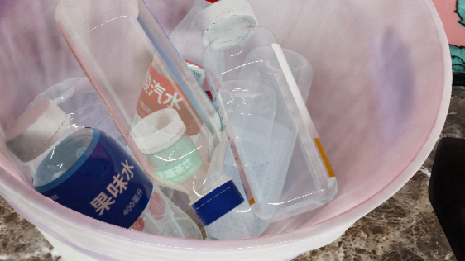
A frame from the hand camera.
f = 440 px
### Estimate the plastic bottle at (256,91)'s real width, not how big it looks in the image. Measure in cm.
around 5.2 cm

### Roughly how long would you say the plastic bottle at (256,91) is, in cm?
around 13.8 cm

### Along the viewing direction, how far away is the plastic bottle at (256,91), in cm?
around 27.1 cm

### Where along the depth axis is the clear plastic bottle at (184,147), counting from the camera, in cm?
around 26.5 cm

